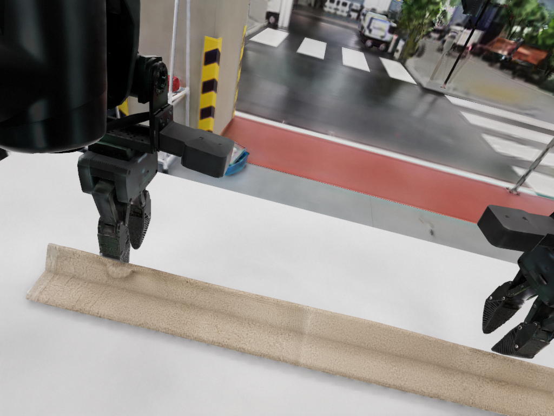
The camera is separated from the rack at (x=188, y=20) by 180 cm.
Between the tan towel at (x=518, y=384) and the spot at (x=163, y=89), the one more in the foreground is the spot at (x=163, y=89).
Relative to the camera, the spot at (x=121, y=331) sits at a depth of 44 cm.
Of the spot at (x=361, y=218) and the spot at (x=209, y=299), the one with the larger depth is the spot at (x=361, y=218).
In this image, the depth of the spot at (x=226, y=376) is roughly 42 cm.
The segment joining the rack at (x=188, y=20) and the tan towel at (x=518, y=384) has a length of 207 cm.
